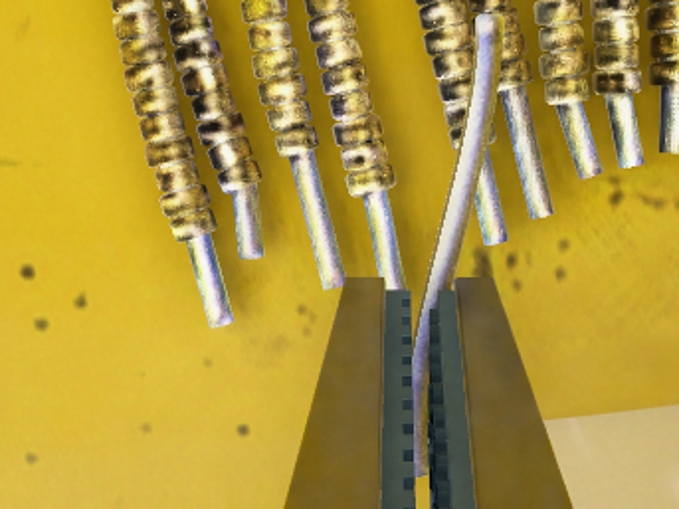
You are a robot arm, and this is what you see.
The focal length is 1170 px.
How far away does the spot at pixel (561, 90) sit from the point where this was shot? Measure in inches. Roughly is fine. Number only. 6
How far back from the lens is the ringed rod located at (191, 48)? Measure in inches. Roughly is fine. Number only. 7
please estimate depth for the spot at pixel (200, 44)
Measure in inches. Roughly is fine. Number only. 7
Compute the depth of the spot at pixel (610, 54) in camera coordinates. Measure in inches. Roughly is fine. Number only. 6
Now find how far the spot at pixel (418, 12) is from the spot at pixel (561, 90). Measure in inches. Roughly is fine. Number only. 1
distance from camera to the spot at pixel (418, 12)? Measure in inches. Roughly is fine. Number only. 7
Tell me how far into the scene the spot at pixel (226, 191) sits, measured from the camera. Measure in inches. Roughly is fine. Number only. 7
